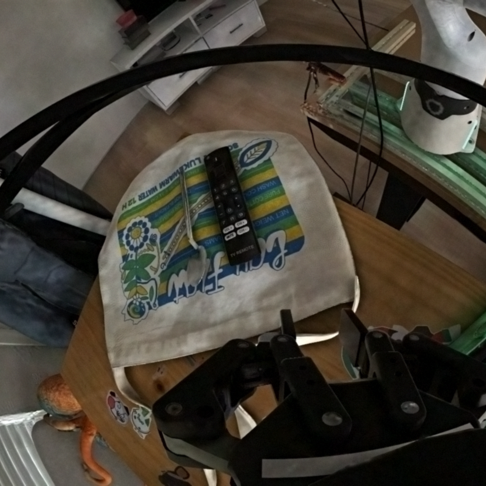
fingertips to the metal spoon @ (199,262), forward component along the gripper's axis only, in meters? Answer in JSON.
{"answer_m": 0.13}
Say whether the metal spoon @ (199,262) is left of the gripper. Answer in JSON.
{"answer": true}
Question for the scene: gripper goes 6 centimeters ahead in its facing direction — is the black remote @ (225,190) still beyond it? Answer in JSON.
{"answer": true}
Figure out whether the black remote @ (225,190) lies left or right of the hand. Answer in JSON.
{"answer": "left"}
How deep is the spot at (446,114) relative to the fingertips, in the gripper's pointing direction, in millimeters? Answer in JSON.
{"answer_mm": 200}
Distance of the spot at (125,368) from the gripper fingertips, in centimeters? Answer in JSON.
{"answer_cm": 31}
